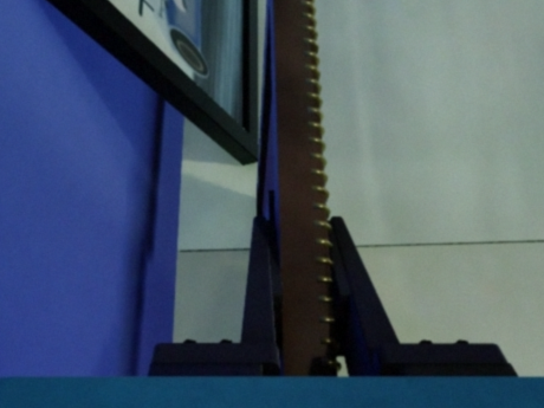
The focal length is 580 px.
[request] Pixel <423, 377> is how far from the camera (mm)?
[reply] Depth: 113 millimetres.
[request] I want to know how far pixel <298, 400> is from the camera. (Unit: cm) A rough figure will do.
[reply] Somewhere near 11 centimetres.
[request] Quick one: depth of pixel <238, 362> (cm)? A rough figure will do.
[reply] The depth is 12 centimetres.
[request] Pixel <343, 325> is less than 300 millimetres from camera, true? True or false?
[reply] true
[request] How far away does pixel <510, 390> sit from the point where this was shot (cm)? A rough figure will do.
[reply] Maybe 11 centimetres.
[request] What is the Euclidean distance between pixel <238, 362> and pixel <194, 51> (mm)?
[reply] It's about 336 millimetres.
